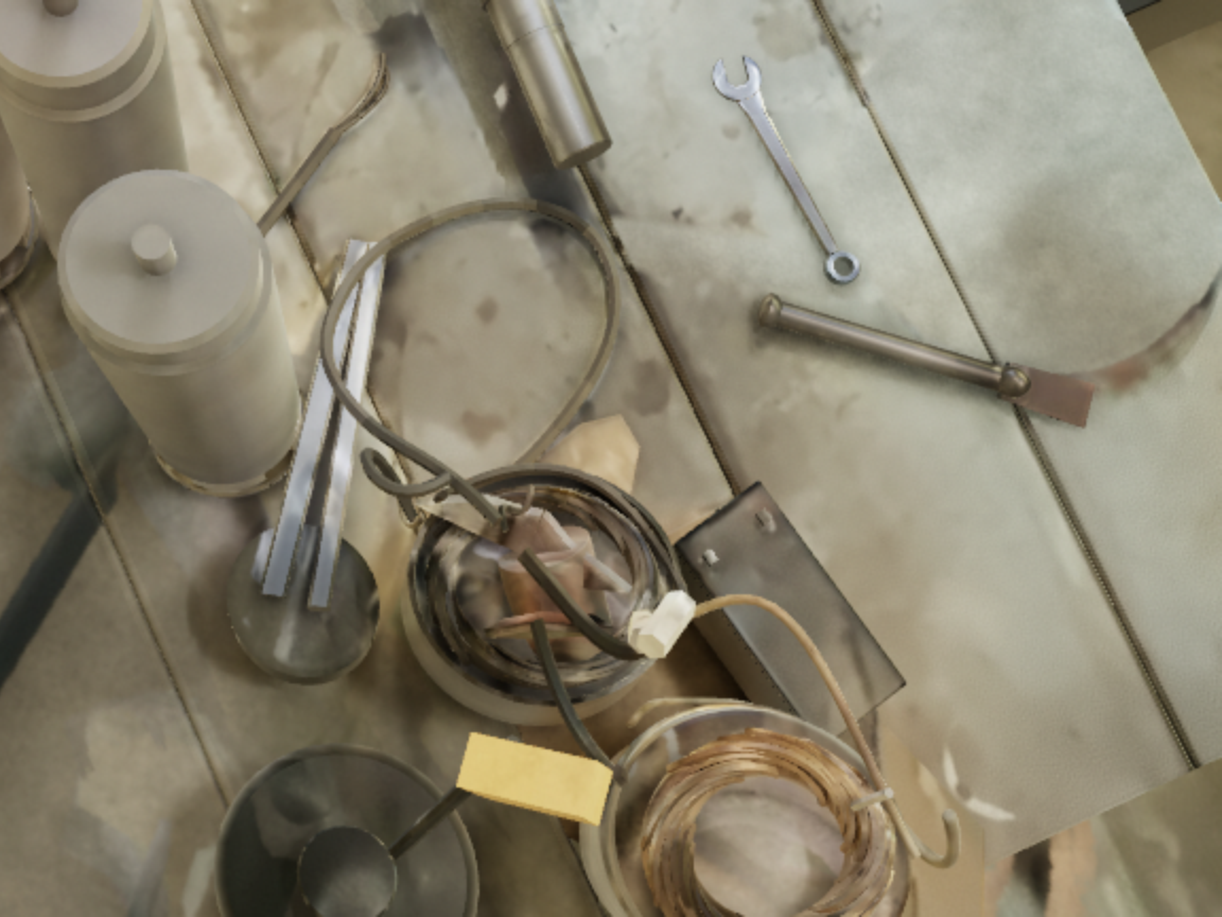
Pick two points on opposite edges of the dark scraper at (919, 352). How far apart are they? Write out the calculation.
Physical size ≈ 22.5 cm
Edge pixels: (762, 303), (1090, 406)
Size in pixels = √((1090 − 762)² + (406 − 303)²) = 344 px
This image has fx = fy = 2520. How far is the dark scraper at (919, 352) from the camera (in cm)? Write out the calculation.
Depth = focal length × physical size ÷ size in pixels = 2520 × 22.5 ÷ 344 = 164.8 cm
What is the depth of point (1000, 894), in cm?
241.0
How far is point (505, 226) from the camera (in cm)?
164.1
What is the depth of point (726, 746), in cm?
137.2
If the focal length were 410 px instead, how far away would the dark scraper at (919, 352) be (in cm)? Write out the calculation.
Depth = focal length × physical size ÷ size in pixels = 410 × 22.5 ÷ 344 = 26.8 cm
